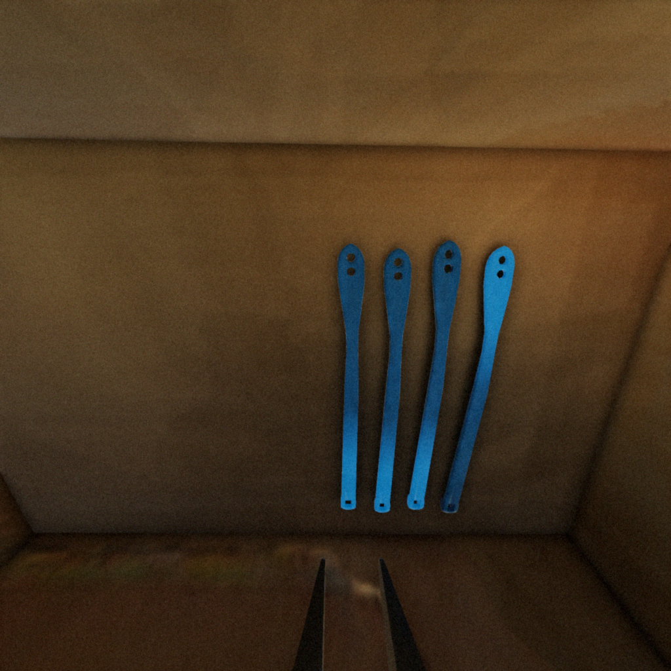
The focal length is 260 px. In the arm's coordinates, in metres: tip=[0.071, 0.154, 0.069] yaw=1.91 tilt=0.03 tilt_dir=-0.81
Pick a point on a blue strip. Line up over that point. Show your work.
Blue strip: at (393, 301)
Going straight down, the gripper lands at: (348, 465)
Gap right in the picture ≈ 0.016 m
Gap up in the picture ≈ 0.085 m
Picture right, in the arm's axes = (cos(yaw), sin(yaw)) = (cos(1.91), sin(1.91)) = (-0.333, 0.943)
Picture up, in the arm's axes = (-sin(yaw), cos(yaw)) = (-0.943, -0.333)
Move = gap right · picture right + gap up · picture up = 0.016 · (-0.333, 0.943) + 0.085 · (-0.943, -0.333) = (-0.085, -0.013) m
New position = tip + move = (0.071, 0.154) + (-0.085, -0.013) = (-0.014, 0.141) m
Length of the move = √((-0.085)² + (-0.013)²) = 0.086 m
Lined up already (within 0.02 m)? 0.086 ≥ 0.02, so no
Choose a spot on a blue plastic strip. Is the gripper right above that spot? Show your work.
Blue plastic strip: at (348, 297)
Going straight down, the gripper lands at: (348, 465)
Gap right in the picture ≈ -0.001 m
Gap up in the picture ≈ 0.087 m
Picture right, in the arm's axes = (cos(yaw), sin(yaw)) = (cos(1.91), sin(1.91)) = (-0.333, 0.943)
Picture up, in the arm's axes = (-sin(yaw), cos(yaw)) = (-0.943, -0.333)
Move = gap right · picture right + gap up · picture up = -0.001 · (-0.333, 0.943) + 0.087 · (-0.943, -0.333) = (-0.082, -0.030) m
New position = tip + move = (0.071, 0.154) + (-0.082, -0.030) = (-0.011, 0.124) m
Length of the move = √((-0.082)² + (-0.030)²) = 0.087 m
Lined up (within 0.02 m)? 0.087 ≥ 0.02, so no
